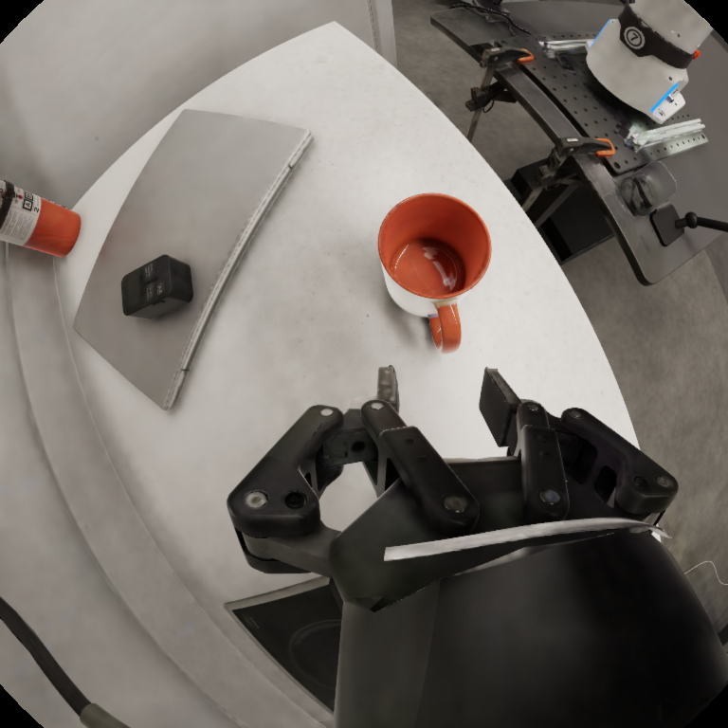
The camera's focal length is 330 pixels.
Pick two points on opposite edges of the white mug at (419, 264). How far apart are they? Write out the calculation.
True size ≈ 7.2 cm
Edges: (378, 250), (475, 285)
Size in the image = sqrt((475 - 378)^2 + (285 - 250)^2) = 103 px
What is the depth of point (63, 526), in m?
0.252
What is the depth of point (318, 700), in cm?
33.1
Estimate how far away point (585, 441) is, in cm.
11.5
